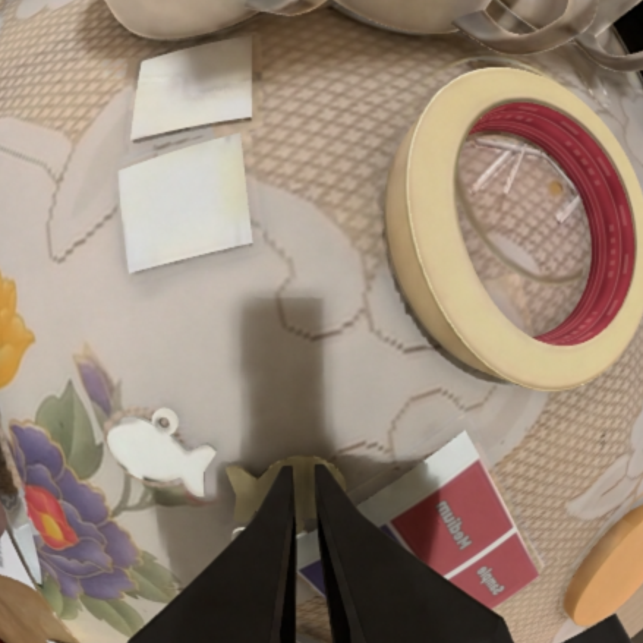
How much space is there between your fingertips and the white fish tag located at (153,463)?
0.054 m
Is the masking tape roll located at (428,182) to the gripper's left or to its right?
right
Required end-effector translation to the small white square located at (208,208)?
left 0.029 m; up 0.079 m; forward 0.034 m
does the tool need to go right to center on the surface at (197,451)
no
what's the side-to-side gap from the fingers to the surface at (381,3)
right 0.030 m
